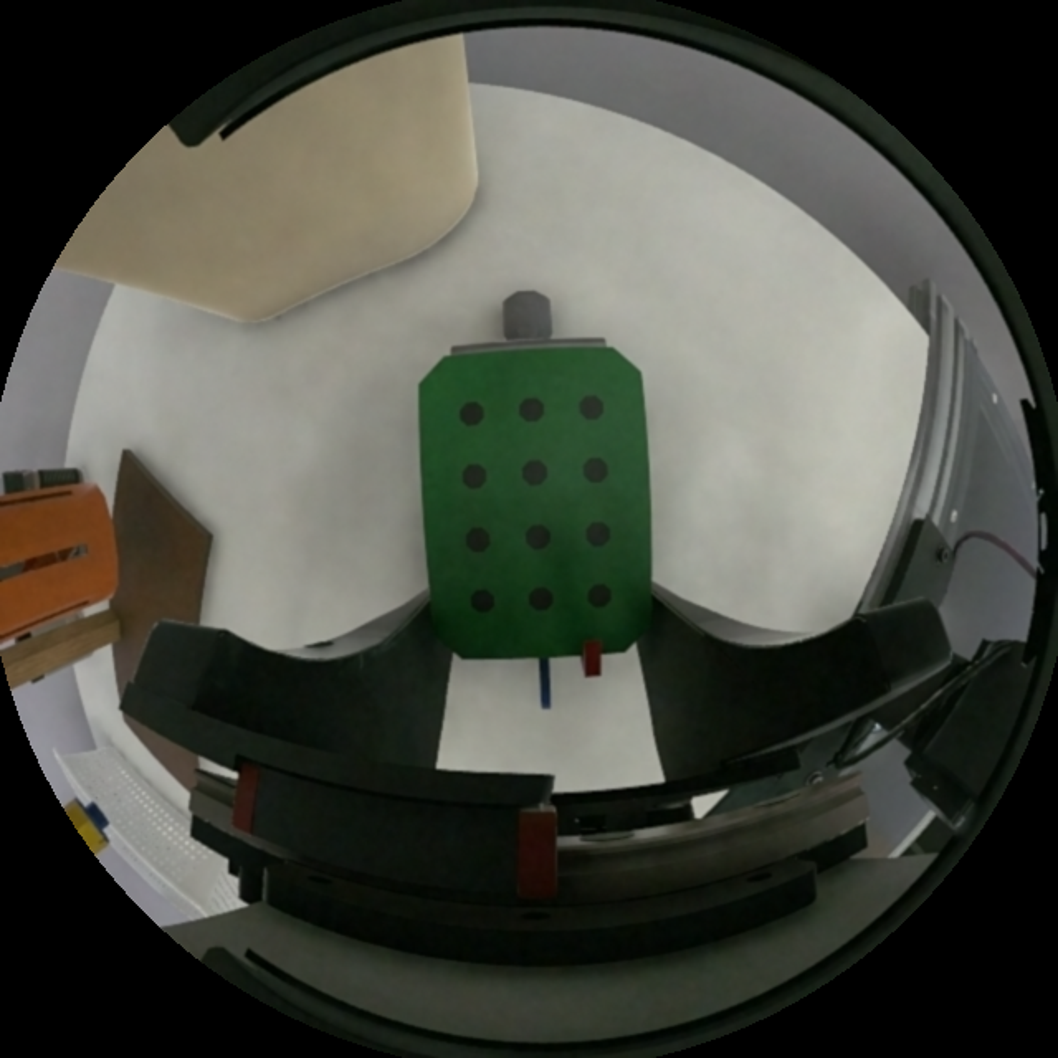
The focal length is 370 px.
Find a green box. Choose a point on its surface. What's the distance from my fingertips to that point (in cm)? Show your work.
Where the fingertips would meet: pixel (540, 569), depth ≈ 14.1 cm
Green box: pixel (556, 546), depth ≈ 10.5 cm
Forward = object depth - fingertip depth = 10.5 - 14.1 = -3.6 cm
Right of the fingertips ≈ 0.3 cm
Down from the fingertips ≈ -1.1 cm
Straight-line distance = √(forward² + right² + down²) = √((-3.6)² + 0.3² + (-1.1)²) = 3.8 cm
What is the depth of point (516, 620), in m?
0.107
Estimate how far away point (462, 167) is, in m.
0.109
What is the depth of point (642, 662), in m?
0.126
